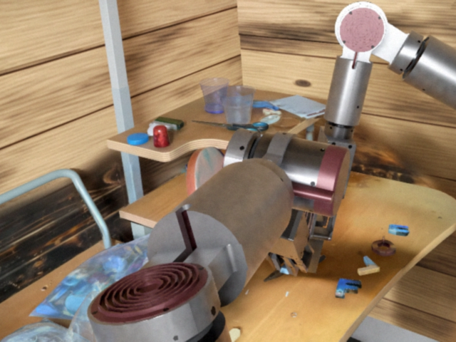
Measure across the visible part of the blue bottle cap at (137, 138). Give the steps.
Physical size ≈ 4.1 cm
Endpoints: (127, 140), (148, 137)
Apparent size = √((148 − 127)² + (140 − 137)²) = 21 px
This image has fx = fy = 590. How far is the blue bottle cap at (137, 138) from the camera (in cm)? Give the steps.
Depth = focal length × physical size ÷ apparent size = 590 × 4.1 ÷ 21 = 115.2 cm
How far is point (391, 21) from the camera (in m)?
1.330
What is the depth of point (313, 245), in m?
0.881
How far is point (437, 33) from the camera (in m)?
1.280
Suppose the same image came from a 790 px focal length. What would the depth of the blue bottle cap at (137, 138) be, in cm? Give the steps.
Depth = focal length × physical size ÷ apparent size = 790 × 4.1 ÷ 21 = 154.2 cm
